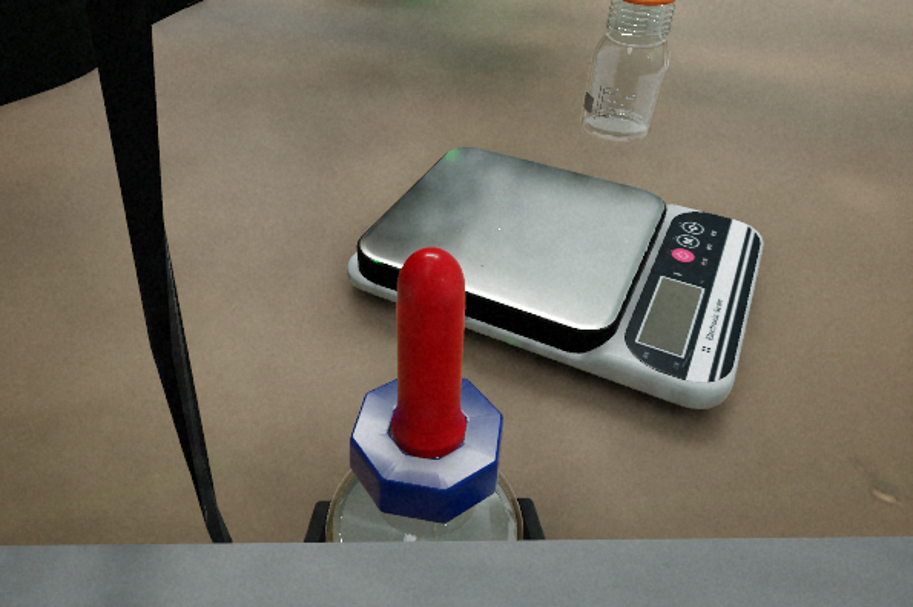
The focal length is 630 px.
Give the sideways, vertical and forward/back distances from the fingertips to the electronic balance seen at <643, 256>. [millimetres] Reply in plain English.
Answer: Estimate: 114 mm to the right, 63 mm up and 146 mm forward.
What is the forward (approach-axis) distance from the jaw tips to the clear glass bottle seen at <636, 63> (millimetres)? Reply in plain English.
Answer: Estimated 286 mm.
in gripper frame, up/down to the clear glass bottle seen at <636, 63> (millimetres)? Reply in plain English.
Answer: Go 179 mm up.
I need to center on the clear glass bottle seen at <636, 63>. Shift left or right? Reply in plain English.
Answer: Easy: right.
